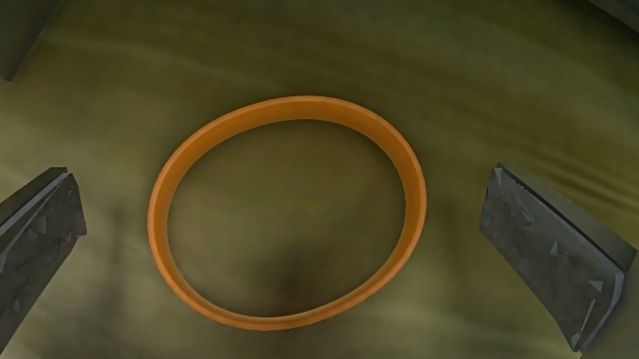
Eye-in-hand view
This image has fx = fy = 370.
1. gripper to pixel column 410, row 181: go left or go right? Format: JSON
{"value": "right"}
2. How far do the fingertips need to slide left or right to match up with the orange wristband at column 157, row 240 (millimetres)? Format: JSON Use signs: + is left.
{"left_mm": 31}
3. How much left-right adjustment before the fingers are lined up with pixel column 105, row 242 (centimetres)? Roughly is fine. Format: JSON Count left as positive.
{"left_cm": 5}
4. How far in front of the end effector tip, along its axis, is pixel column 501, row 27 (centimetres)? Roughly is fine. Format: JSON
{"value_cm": 7}
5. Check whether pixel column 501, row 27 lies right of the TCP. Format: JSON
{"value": true}
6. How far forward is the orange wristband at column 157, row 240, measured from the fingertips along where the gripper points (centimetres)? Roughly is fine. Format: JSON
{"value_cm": 1}
